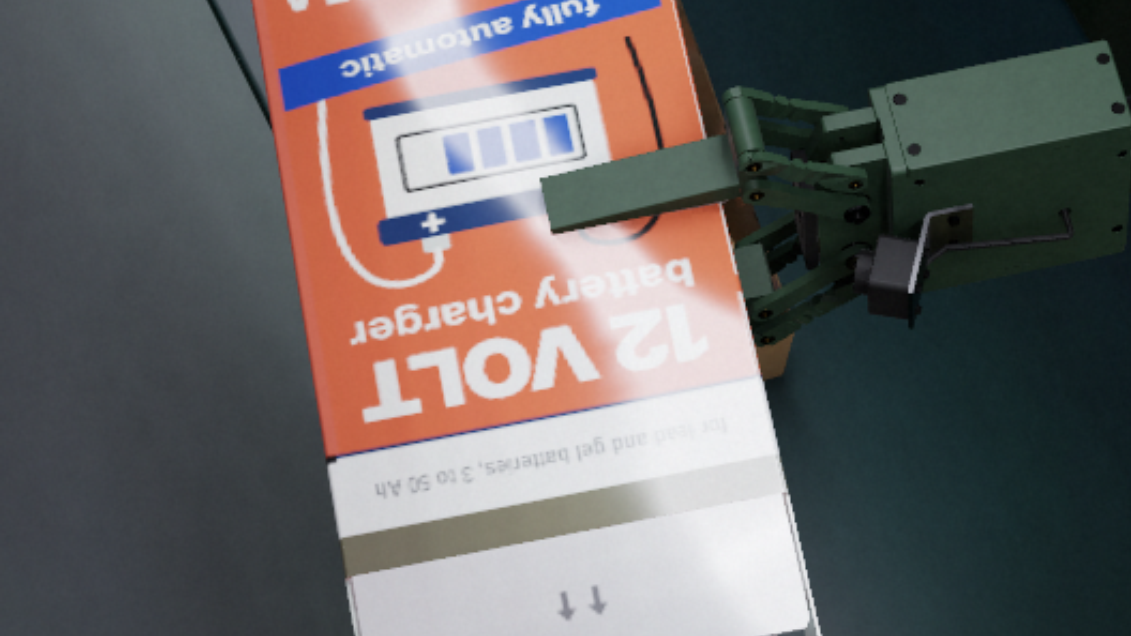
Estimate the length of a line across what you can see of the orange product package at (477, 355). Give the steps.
Actual span ~ 16.2 cm
Edge pixels: (313, 383), (746, 310)
Span in pixels = sqrt((746 - 313)**2 + (383 - 310)**2) = 439 px
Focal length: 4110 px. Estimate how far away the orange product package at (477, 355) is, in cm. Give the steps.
Depth = focal length * actual span / span in pixels = 4110 * 16.2 / 439 = 151.7 cm
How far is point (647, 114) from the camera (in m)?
1.56
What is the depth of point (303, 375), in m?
1.82
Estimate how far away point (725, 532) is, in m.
1.47
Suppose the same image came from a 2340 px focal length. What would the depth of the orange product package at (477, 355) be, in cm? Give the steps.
Depth = focal length * actual span / span in pixels = 2340 * 16.2 / 439 = 86.4 cm
